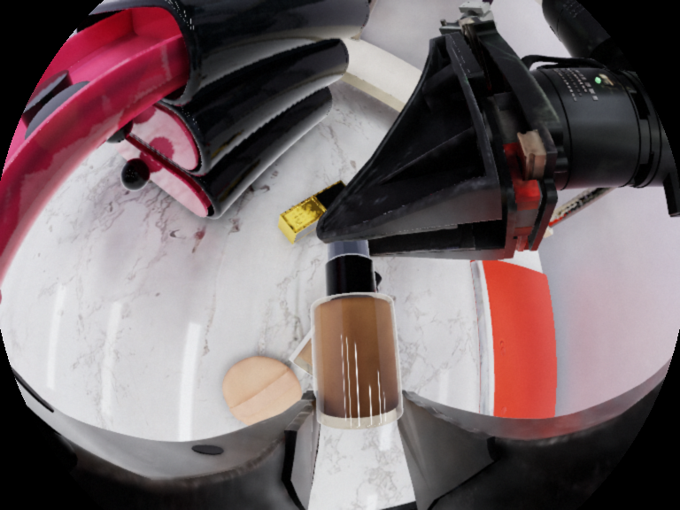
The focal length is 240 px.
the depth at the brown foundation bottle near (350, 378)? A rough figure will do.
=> About 3 inches.
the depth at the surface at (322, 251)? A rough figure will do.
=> About 9 inches.
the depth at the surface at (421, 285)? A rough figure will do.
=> About 10 inches.
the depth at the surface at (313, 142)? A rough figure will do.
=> About 11 inches.
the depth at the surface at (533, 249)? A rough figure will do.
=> About 3 inches.
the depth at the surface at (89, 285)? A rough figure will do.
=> About 5 inches.
